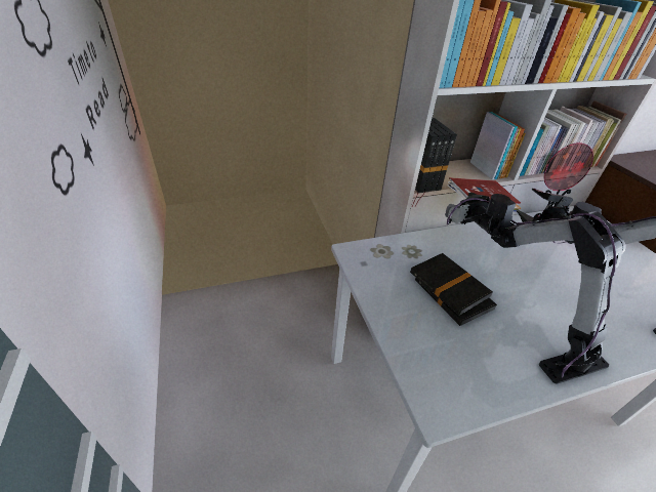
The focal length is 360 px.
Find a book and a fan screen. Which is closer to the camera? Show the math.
Book: at (446, 280), depth: about 124.4 cm
Fan screen: at (581, 155), depth: about 145.8 cm
Compare the depths: 124.4 < 145.8
Closer: book
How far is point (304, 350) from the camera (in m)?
1.918
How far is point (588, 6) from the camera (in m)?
1.151
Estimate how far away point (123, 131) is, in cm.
186.1
